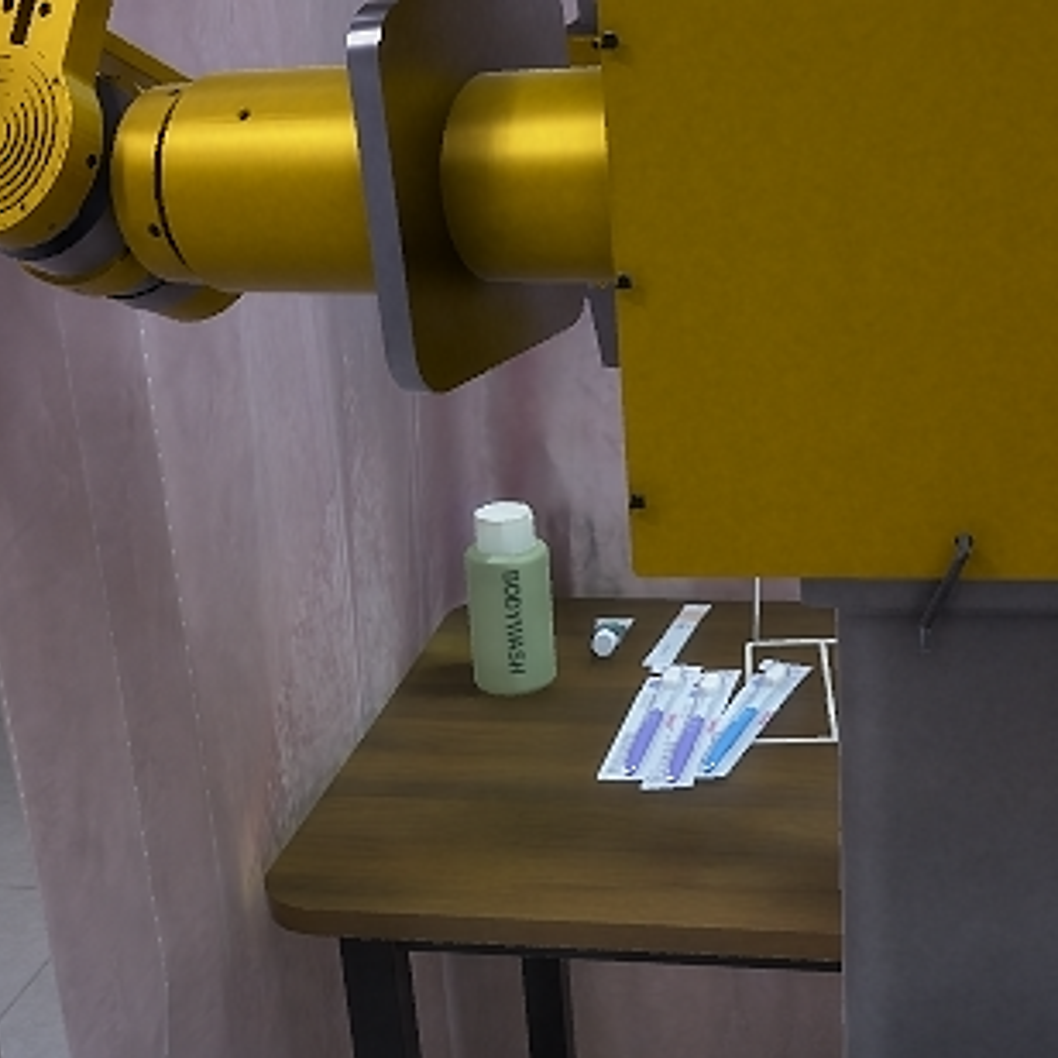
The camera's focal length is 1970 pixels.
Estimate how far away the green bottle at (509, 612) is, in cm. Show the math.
Actual span ≈ 12.1 cm
Edges: (506, 557), (515, 693)
Span in the image = √((515 − 506)² + (693 − 557)²) = 136 px
Distance from the camera = focal length × actual span ÷ span in the image = 1970 × 12.1 ÷ 136 = 175.3 cm
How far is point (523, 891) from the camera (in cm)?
136.6
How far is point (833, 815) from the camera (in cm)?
143.7
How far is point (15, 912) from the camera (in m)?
2.942
